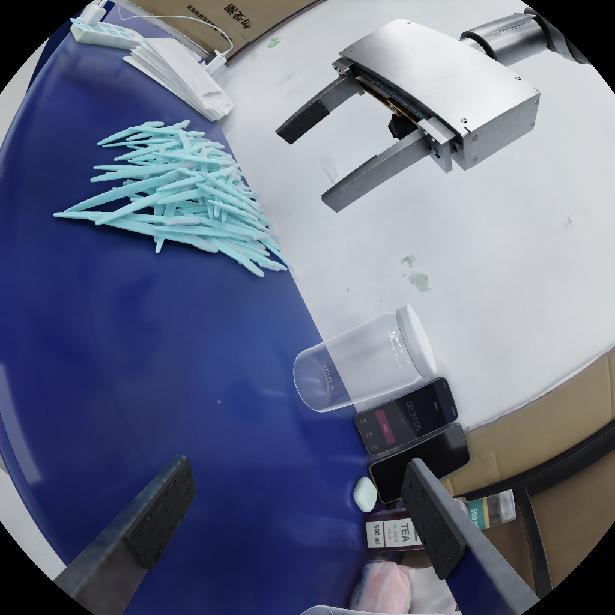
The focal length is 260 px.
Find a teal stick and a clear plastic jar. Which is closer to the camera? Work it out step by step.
Teal stick: at (173, 228), depth: about 21.7 cm
Clear plastic jar: at (366, 367), depth: about 24.4 cm
Compare the depths: 21.7 < 24.4
Closer: teal stick
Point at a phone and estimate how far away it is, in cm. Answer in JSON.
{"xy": [406, 421], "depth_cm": 33.8}
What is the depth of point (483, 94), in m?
0.099
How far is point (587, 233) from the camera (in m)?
0.207
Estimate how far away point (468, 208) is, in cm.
29.9
